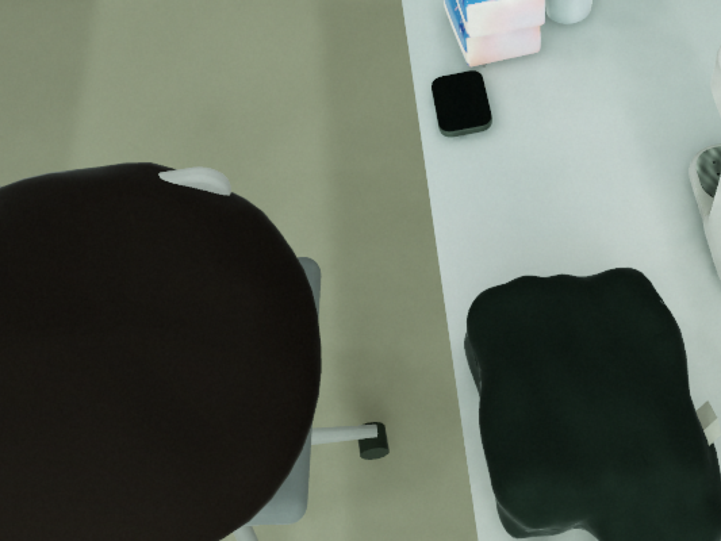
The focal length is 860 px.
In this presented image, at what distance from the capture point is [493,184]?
1074mm

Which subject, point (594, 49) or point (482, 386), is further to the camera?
point (594, 49)

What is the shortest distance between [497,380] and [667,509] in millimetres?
186

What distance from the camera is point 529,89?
3.757 feet

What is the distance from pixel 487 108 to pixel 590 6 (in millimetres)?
226

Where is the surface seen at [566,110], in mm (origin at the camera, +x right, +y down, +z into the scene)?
(269, -209, 1115)

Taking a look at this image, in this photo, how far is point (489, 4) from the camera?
108.9cm

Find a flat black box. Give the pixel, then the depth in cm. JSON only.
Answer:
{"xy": [466, 116], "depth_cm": 112.2}

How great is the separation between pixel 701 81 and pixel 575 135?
0.590 ft

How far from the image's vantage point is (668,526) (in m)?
0.749

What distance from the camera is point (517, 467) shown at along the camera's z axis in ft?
2.503

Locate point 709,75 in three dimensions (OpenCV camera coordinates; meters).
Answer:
(0.451, -0.252, 1.103)

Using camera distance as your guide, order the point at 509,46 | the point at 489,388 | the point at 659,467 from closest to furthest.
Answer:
the point at 659,467
the point at 489,388
the point at 509,46

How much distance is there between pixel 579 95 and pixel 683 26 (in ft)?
0.597

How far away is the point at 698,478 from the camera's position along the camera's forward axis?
75.3cm

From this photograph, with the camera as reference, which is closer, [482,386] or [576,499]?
[576,499]

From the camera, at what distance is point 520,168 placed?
1.080 meters

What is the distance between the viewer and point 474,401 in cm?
92.7
